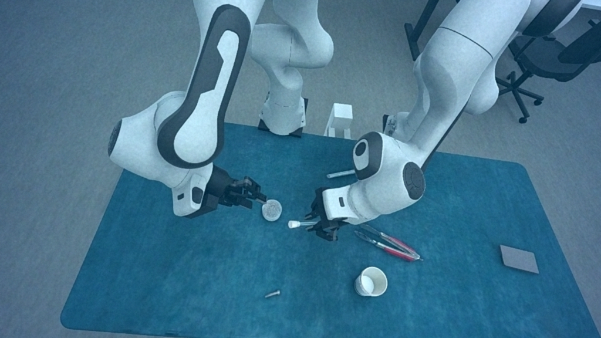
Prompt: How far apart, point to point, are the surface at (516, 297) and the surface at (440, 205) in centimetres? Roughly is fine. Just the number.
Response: 35

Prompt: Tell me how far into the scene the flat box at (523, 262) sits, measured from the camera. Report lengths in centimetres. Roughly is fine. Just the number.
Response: 92

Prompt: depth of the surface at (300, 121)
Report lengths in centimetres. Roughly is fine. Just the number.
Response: 106

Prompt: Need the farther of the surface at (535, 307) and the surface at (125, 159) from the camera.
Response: surface at (535, 307)

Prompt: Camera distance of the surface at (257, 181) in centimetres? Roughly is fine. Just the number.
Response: 96

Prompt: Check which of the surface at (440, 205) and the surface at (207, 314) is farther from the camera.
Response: surface at (440, 205)

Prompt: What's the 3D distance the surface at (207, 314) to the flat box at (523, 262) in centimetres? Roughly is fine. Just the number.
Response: 101

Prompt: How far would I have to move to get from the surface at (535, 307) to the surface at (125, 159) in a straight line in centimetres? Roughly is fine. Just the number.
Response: 118

